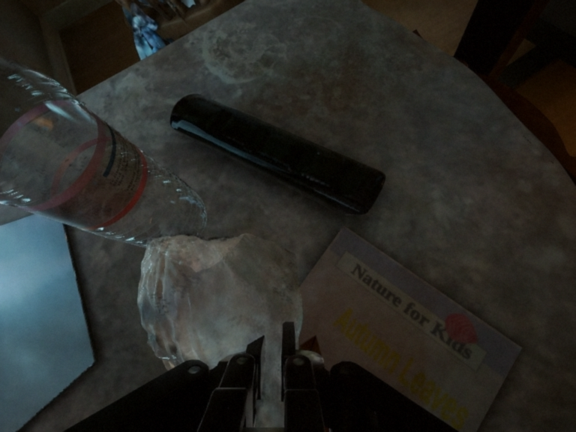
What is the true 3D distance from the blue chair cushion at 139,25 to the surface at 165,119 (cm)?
51.2
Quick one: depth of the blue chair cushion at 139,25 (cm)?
64.4
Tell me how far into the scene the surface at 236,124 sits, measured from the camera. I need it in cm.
25.8
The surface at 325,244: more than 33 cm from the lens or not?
no
